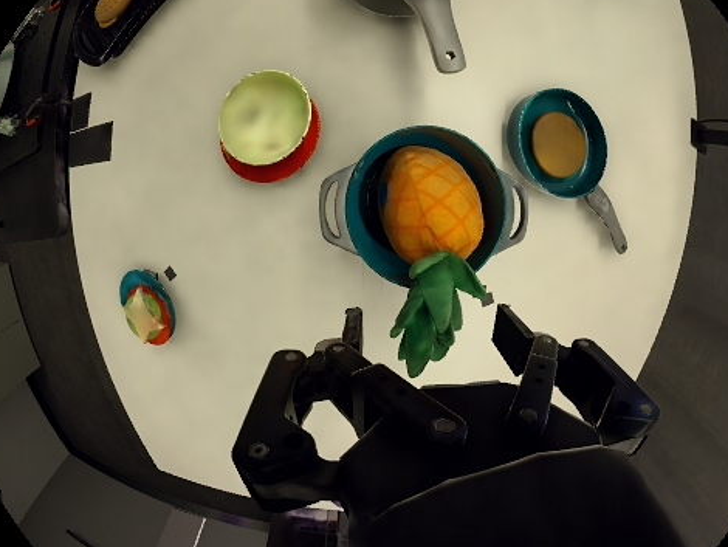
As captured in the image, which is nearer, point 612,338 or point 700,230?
point 612,338

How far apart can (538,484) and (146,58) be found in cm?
44.2

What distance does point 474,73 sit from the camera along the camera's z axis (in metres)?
0.23

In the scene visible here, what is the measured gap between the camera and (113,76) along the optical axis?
224 mm

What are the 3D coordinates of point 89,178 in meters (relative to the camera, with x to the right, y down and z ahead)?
(-0.365, -0.125, 0.265)

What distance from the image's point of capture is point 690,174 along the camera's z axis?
23.3cm

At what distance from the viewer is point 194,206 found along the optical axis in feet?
0.91

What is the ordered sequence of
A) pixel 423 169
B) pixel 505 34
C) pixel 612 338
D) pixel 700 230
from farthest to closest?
pixel 700 230
pixel 612 338
pixel 505 34
pixel 423 169

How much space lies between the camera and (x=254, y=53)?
227 mm

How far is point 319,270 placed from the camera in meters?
0.30

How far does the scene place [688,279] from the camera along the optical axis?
52.4 cm

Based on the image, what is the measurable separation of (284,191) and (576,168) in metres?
0.29

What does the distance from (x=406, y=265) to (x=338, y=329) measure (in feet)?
0.37

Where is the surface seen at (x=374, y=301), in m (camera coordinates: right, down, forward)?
(0.010, 0.029, 0.306)

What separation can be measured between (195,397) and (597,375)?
45.7cm

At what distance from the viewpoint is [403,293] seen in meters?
0.30

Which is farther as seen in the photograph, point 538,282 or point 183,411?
point 183,411
